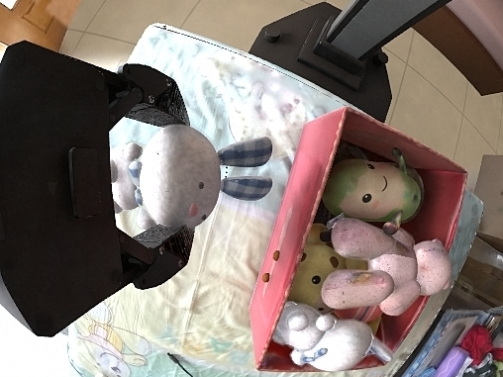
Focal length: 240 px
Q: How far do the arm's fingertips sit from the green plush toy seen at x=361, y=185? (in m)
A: Roughly 0.159 meters
